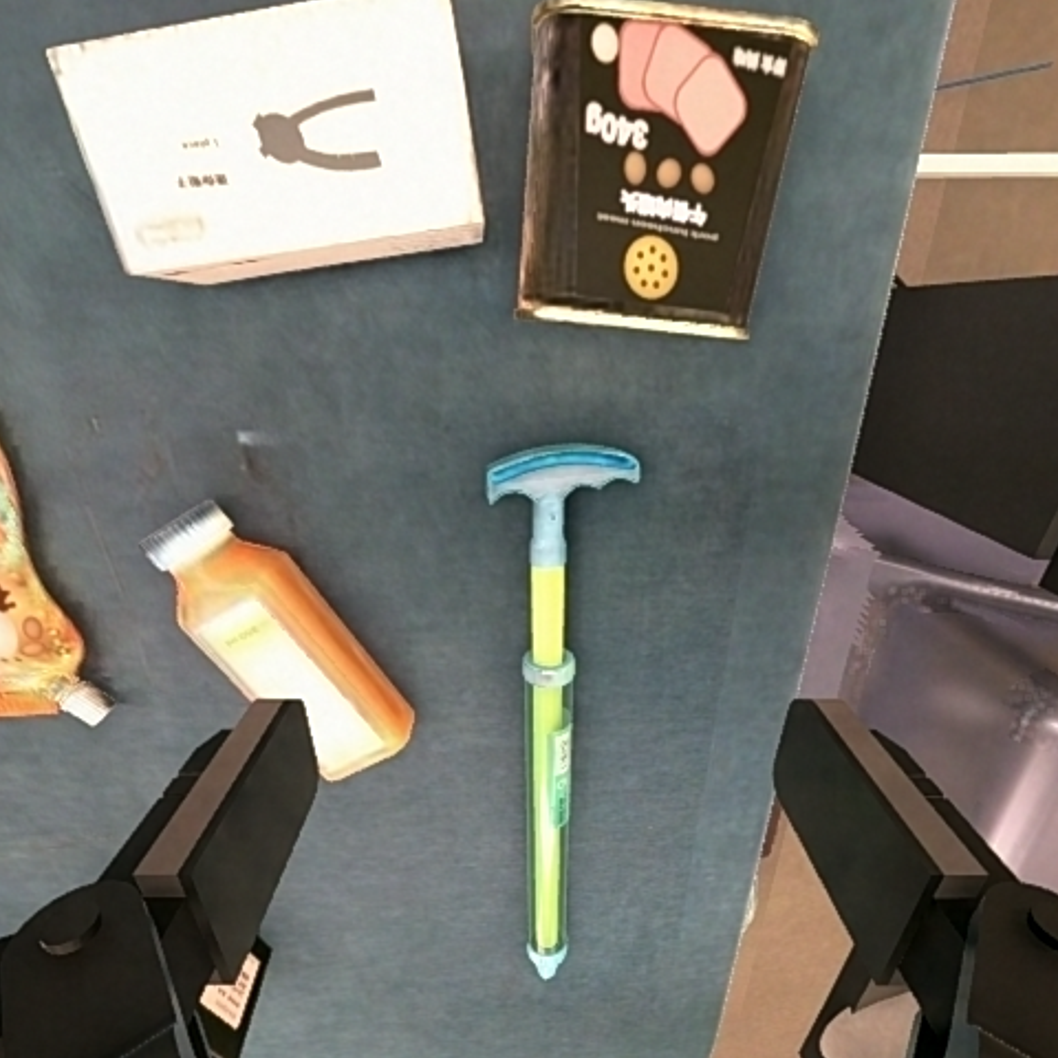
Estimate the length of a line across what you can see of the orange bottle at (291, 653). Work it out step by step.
Real span ≈ 14.6 cm
Opposite edges: (197, 551), (387, 757)
Span in pixels = √((387 − 197)² + (757 − 551)²) = 280 px
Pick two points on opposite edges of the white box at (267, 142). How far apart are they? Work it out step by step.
Real span ≈ 12.8 cm
Opposite edges: (88, 172), (466, 109)
Span in pixels = √((466 − 88)² + (172 − 109)²) = 383 px
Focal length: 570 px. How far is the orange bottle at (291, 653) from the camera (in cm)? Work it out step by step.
Depth = focal length × real span ÷ span in pixels = 570 × 14.6 ÷ 280 = 29.7 cm
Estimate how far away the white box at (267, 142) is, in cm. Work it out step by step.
Depth = focal length × real span ÷ span in pixels = 570 × 12.8 ÷ 383 = 19.0 cm
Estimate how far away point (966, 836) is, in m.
0.07
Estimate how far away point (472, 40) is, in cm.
21.7
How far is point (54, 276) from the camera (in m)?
0.25
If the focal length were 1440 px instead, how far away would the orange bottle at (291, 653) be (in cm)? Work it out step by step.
Depth = focal length × real span ÷ span in pixels = 1440 × 14.6 ÷ 280 = 75.1 cm
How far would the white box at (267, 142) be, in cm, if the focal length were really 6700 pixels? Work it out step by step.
Depth = focal length × real span ÷ span in pixels = 6700 × 12.8 ÷ 383 = 223.9 cm
